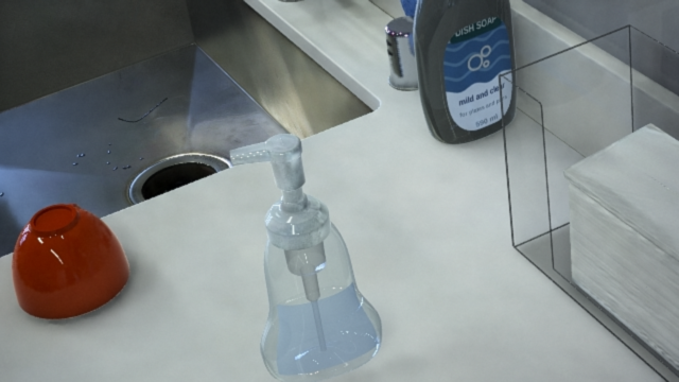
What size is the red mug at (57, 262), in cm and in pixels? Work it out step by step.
Actual span ≈ 8.7 cm
Edges: (12, 278), (119, 242)
Span in the image = √((119 − 12)² + (278 − 242)²) = 113 px
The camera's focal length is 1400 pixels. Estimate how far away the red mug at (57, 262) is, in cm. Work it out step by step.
Depth = focal length × actual span ÷ span in the image = 1400 × 8.7 ÷ 113 = 107.8 cm
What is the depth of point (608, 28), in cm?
109.5
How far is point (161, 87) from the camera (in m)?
1.738
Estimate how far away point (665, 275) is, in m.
0.914
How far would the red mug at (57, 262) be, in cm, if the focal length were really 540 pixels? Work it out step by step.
Depth = focal length × actual span ÷ span in the image = 540 × 8.7 ÷ 113 = 41.6 cm
